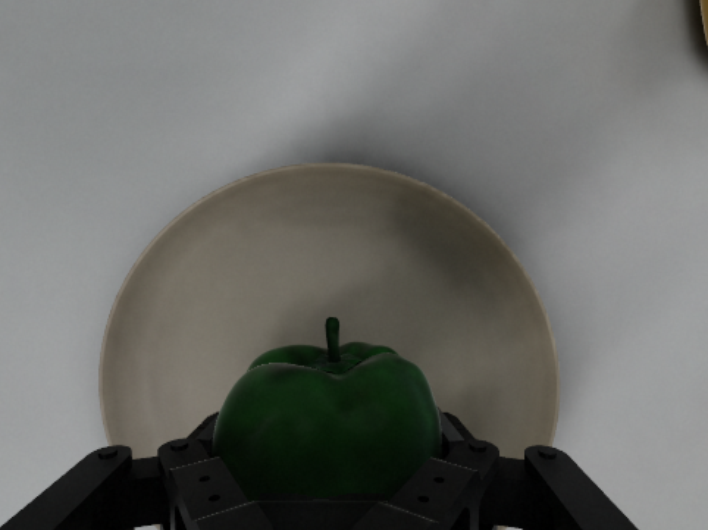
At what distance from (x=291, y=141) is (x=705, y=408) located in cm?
26.8

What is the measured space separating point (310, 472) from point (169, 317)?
141mm

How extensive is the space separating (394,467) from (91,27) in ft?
0.820

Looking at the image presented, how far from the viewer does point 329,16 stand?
0.751ft

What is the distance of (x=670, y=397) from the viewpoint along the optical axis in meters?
0.250

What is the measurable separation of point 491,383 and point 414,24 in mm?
190

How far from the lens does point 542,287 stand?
0.798 ft

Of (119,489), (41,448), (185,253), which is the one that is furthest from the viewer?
(41,448)

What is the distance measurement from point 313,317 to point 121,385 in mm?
102

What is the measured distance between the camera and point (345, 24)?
0.753ft

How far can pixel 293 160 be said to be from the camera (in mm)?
236

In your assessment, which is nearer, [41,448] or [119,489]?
[119,489]

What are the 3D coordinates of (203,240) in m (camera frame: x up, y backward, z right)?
(0.013, -0.229, -0.076)

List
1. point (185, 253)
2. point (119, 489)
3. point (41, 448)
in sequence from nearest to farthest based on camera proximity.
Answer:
point (119, 489), point (185, 253), point (41, 448)

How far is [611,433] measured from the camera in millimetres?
252

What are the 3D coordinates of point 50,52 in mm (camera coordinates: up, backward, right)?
(108, -231, -154)

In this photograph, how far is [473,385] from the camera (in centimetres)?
24.3

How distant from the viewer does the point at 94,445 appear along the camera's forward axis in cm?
25.2

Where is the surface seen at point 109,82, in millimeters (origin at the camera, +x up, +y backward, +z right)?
(93, -232, -125)

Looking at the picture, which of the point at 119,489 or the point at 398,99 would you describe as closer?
the point at 119,489

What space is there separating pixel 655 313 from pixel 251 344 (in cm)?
21.7

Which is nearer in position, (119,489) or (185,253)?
(119,489)

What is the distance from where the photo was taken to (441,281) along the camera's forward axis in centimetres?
23.8
